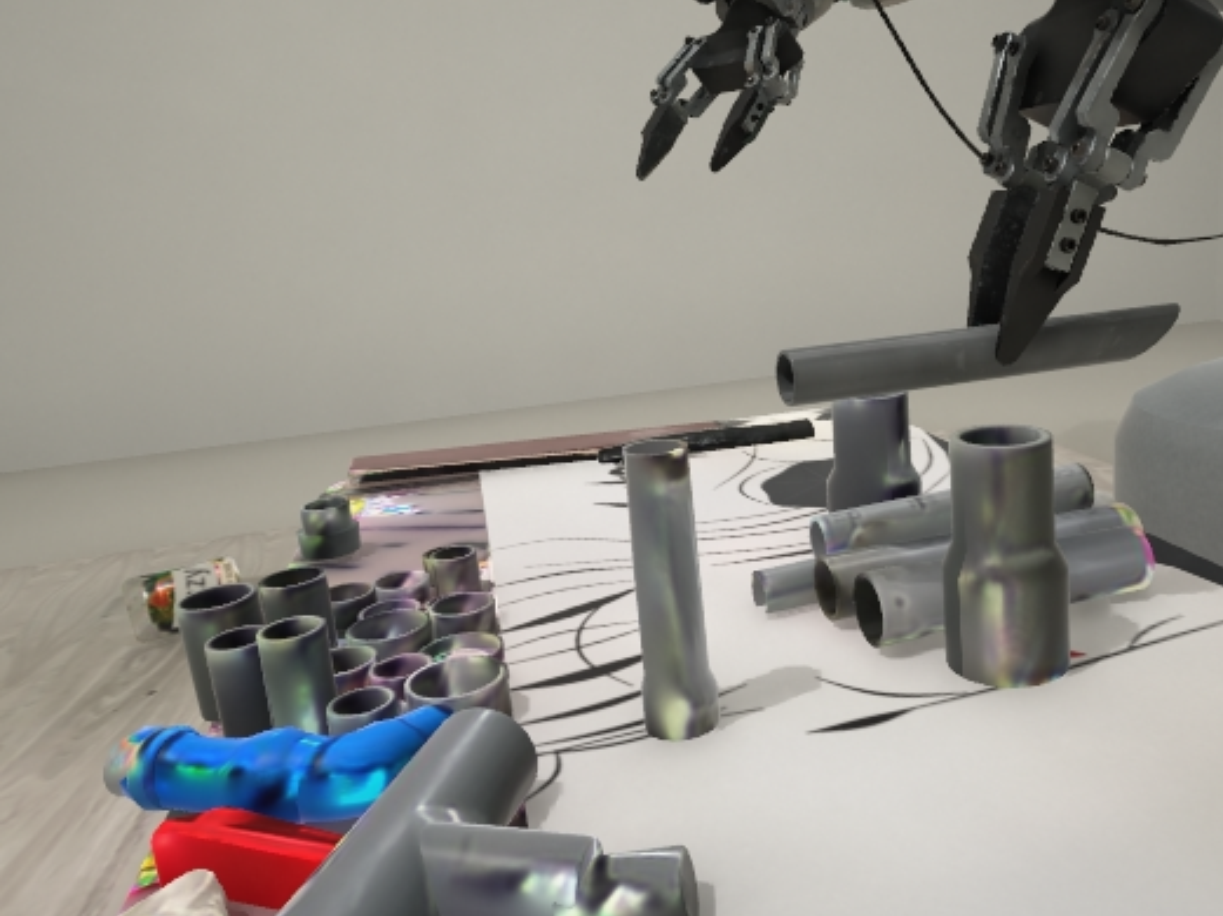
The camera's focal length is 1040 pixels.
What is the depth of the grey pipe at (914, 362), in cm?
38.7
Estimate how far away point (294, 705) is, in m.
0.337
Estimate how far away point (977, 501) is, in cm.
34.3
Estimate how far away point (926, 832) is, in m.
0.276
